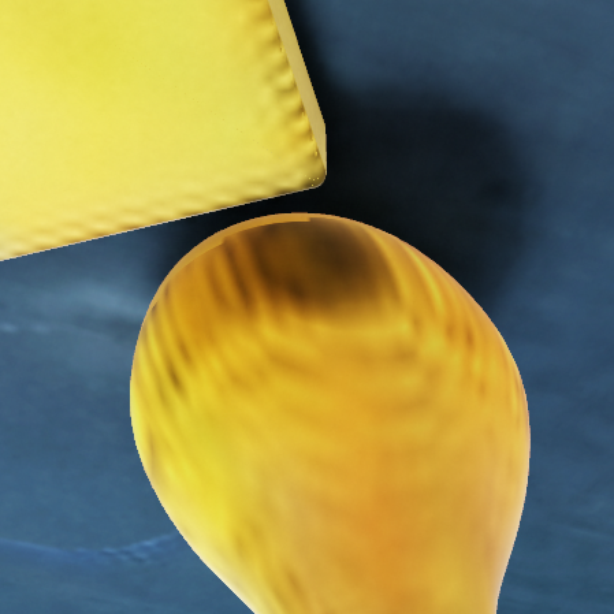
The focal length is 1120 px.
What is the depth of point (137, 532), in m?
0.312
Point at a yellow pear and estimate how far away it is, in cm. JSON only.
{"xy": [379, 431], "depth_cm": 18.2}
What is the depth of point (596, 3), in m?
0.205
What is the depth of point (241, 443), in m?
0.188
